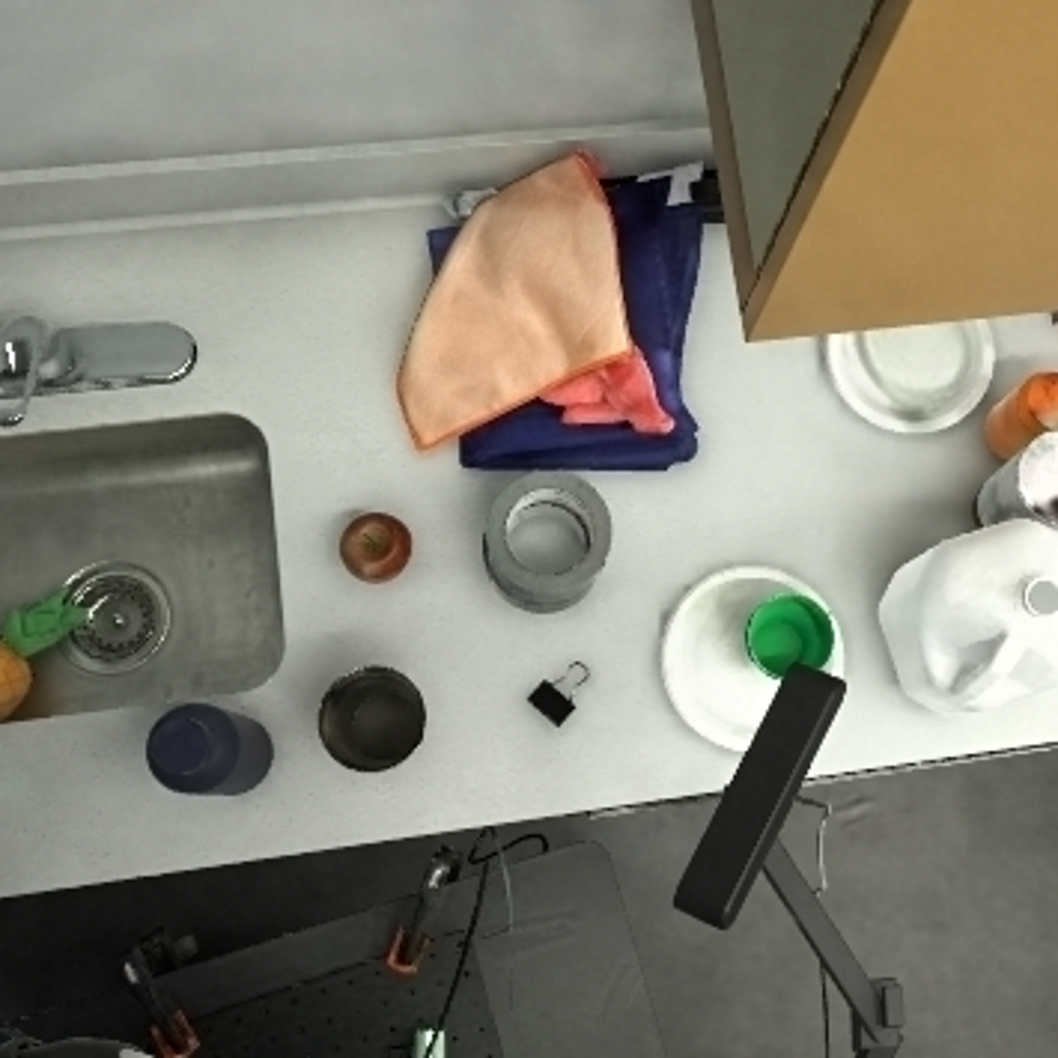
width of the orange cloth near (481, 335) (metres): 0.22
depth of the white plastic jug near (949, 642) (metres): 1.28
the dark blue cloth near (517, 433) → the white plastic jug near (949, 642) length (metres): 0.45
